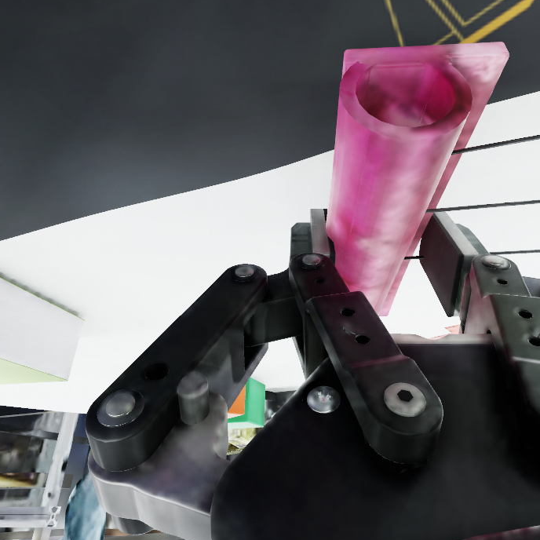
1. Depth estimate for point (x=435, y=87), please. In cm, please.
9.7 cm
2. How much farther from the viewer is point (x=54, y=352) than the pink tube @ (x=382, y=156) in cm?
24.6 cm
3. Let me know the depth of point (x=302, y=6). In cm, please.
12.3 cm
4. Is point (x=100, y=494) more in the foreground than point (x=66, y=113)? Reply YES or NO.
YES
